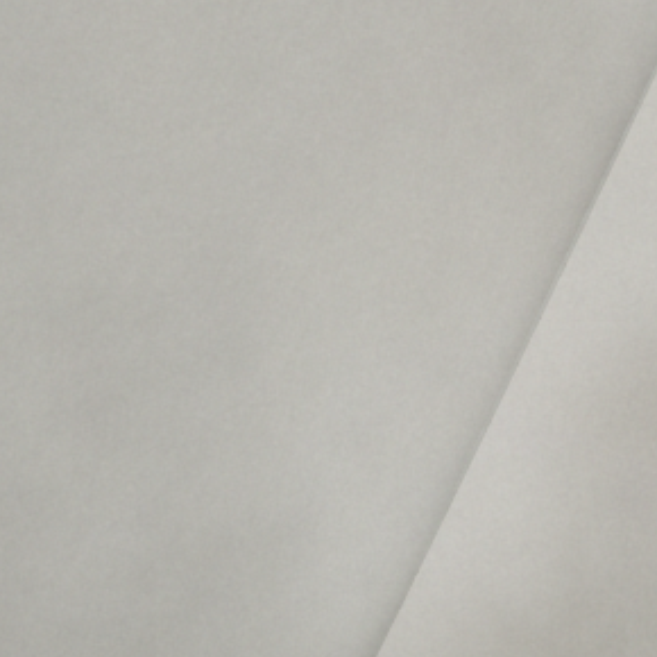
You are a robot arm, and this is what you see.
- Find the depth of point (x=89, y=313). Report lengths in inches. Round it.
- Maybe 5 inches.
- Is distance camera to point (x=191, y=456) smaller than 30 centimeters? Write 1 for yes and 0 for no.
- 1
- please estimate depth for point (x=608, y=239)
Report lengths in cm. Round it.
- That's 29 centimeters.
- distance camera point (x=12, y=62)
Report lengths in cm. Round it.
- It's about 11 centimeters away.
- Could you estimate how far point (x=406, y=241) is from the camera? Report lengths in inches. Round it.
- Around 8 inches.
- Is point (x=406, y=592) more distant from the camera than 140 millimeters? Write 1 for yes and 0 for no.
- 1
